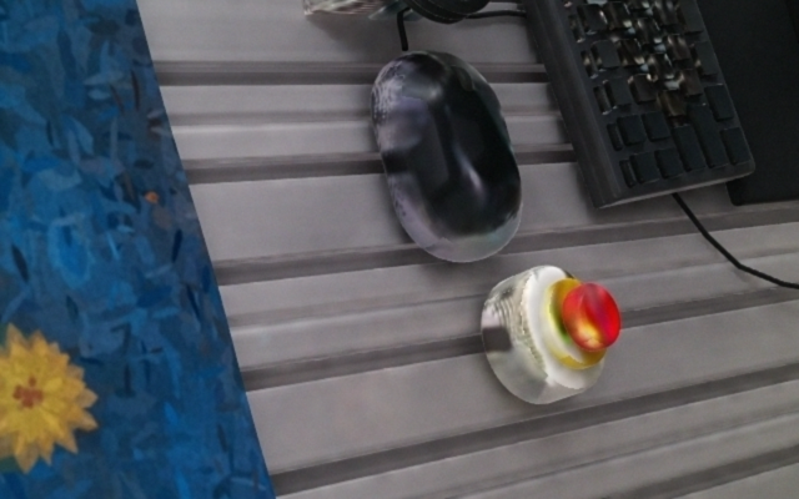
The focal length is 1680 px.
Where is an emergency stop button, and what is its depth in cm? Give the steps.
Pixel: (541, 327)
Opposite edges: (516, 395), (572, 274)
Apparent size = √((572 - 516)² + (395 - 274)²) = 133 px
Actual size ≈ 5.5 cm
Depth = focal length · actual size / apparent size = 1680 · 5.5 / 133 = 69.5 cm
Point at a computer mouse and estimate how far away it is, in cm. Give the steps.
Pixel: (470, 217)
Opposite edges: (419, 51), (476, 260)
Apparent size = √((476 - 419)² + (260 - 51)²) = 217 px
Actual size ≈ 9.0 cm
Depth = focal length · actual size / apparent size = 1680 · 9.0 / 217 = 69.7 cm
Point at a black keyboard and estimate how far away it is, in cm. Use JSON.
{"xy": [649, 112], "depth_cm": 78.8}
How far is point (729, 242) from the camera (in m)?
0.84
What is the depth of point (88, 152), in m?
0.60
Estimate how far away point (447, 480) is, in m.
0.67
